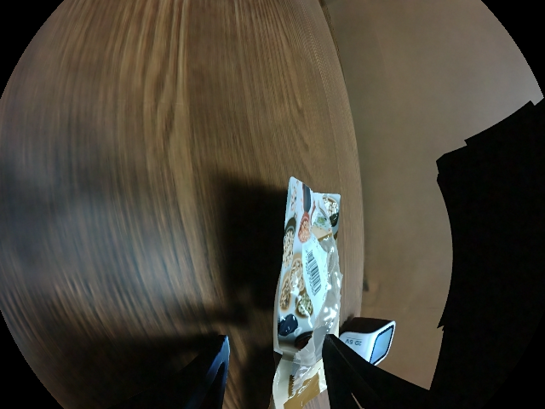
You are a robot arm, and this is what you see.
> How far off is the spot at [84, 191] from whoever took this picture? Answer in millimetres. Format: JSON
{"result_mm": 45}
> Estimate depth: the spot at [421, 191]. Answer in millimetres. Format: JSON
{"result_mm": 316}
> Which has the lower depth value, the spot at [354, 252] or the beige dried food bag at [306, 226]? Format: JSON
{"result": "beige dried food bag at [306, 226]"}
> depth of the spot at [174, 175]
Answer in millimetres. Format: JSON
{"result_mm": 74}
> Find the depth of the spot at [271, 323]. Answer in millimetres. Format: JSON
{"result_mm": 124}
